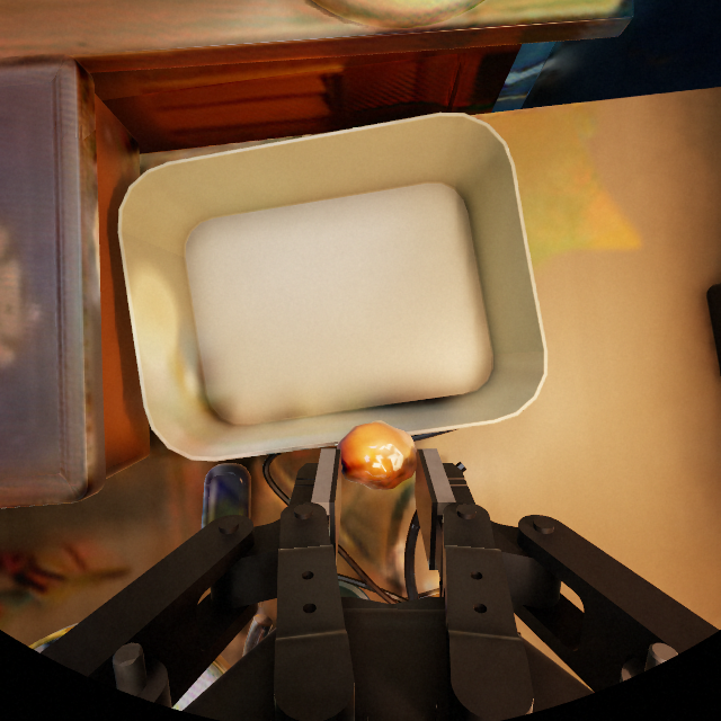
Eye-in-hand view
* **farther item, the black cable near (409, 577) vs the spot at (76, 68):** The black cable near (409, 577).
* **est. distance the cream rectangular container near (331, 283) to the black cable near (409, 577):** 6 inches.
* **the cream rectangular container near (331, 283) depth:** 10 inches.
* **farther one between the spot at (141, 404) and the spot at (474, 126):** The spot at (141, 404).
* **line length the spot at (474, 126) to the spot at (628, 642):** 7 inches.
